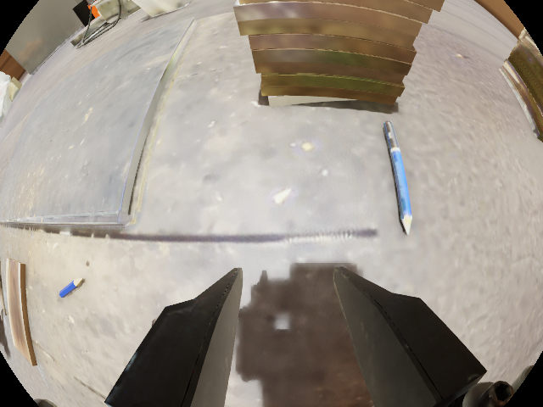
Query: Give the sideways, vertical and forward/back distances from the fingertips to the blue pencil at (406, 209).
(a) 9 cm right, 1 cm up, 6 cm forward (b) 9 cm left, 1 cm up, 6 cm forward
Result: a
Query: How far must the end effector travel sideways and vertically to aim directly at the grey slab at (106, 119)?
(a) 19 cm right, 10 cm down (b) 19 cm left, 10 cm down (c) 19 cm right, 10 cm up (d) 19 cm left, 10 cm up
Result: d
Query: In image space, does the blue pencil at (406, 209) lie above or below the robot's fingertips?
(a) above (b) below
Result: a
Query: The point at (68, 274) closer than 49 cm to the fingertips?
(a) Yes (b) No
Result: a
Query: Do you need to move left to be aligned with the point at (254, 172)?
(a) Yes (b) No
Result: a
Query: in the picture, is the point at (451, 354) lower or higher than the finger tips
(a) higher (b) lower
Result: b
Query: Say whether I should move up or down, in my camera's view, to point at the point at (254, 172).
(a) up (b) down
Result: a
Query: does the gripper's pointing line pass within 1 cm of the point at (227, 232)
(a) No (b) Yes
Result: a
